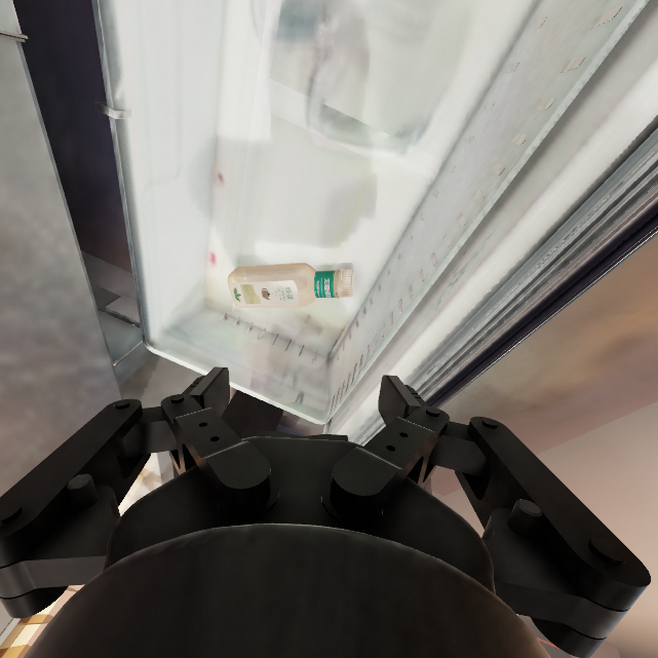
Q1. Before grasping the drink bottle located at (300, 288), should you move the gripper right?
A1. No

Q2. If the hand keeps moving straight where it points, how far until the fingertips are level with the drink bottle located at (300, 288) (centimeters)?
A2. About 27.4 cm

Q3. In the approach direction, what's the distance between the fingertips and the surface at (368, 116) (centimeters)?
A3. About 24.2 cm

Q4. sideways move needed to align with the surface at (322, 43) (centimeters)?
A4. Right 1.3 cm

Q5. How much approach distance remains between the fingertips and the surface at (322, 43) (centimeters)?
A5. About 23.4 cm

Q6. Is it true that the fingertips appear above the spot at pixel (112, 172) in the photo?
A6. No

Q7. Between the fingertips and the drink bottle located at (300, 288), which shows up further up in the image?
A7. The drink bottle located at (300, 288)

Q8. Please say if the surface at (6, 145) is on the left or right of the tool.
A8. Left

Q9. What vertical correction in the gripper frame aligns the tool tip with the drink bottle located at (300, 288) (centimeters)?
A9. Up 3.1 cm

